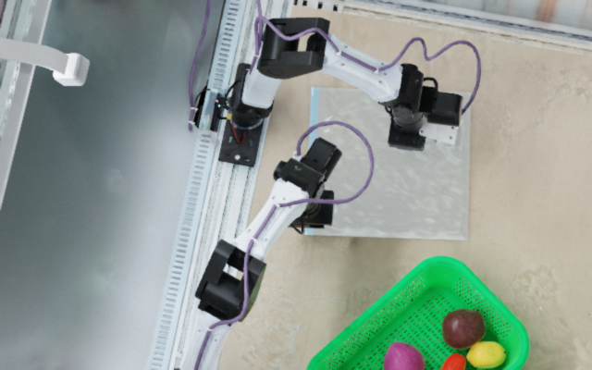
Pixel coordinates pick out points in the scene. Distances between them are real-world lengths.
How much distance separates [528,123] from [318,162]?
1.649 feet

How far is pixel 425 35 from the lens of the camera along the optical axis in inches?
175.05

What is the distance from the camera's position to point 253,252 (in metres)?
3.90

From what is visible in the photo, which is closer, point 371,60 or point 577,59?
point 371,60

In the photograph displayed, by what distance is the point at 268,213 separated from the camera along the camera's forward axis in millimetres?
3954

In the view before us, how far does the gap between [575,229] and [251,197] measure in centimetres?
61.0

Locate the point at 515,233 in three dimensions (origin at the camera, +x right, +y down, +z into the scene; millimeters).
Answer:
(410, 91, 4320)

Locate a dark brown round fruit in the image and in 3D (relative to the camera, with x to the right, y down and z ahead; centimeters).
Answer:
[464,320], at (30.5, 24.5, 418.8)

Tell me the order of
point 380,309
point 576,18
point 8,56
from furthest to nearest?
point 576,18 → point 380,309 → point 8,56

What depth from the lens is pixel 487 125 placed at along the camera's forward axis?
14.396 ft

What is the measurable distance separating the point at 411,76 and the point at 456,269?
371mm

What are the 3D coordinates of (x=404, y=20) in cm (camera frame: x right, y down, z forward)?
(21.0, -31.7, 447.6)

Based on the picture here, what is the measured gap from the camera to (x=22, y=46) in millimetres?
3373

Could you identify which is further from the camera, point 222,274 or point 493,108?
point 493,108

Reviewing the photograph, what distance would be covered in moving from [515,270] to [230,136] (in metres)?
0.59

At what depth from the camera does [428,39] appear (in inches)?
174.95

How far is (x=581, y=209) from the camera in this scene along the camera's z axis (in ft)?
14.22

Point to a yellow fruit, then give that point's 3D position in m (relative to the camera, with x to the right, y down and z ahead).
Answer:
(487, 359), at (0.346, 0.316, 4.189)

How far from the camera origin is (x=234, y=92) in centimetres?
433.8
